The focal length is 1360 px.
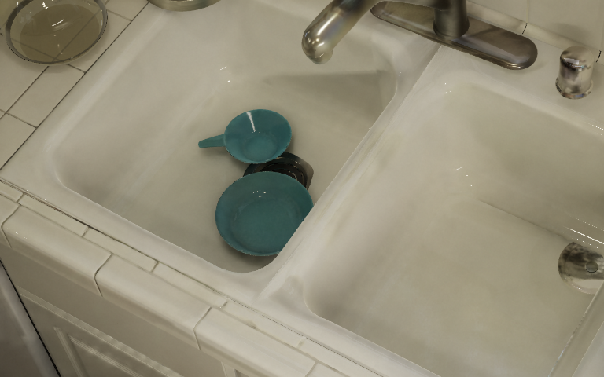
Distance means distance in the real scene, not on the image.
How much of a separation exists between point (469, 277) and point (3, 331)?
758 millimetres

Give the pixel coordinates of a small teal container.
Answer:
[242,137]

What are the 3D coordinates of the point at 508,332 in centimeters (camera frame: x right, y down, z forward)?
(27.9, 19.5, 183.7)

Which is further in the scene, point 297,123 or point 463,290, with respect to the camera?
point 297,123

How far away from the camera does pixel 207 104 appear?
83.15 inches

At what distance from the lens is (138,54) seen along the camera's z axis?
196.2 cm

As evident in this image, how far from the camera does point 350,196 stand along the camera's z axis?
1.786 m

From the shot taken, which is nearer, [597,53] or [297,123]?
[597,53]

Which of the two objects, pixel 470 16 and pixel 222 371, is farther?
pixel 470 16

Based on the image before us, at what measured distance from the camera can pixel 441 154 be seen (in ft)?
6.415

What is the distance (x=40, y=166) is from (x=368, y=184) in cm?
44.4

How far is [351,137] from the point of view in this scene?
6.723 ft

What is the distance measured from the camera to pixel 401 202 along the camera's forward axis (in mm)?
1908

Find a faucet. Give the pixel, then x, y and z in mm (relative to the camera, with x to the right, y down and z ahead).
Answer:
(484, 45), at (251, -198, 1878)

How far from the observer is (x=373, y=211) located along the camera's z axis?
1842 mm

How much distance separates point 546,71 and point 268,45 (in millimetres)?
439

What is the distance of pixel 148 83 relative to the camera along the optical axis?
200.4cm

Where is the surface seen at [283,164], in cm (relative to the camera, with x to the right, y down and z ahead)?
(-2.8, -3.6, 205.3)

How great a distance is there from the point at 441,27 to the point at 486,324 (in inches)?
16.32
